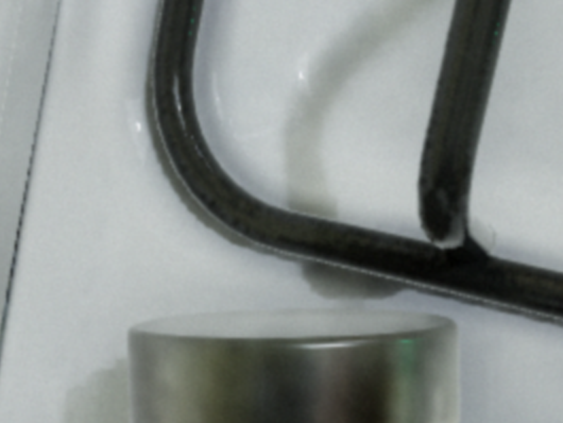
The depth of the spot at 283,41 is 0.18 m.
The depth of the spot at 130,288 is 0.17 m.
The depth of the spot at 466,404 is 0.15 m.
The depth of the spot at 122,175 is 0.17 m.
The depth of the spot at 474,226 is 0.13 m.
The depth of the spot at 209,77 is 0.17 m.
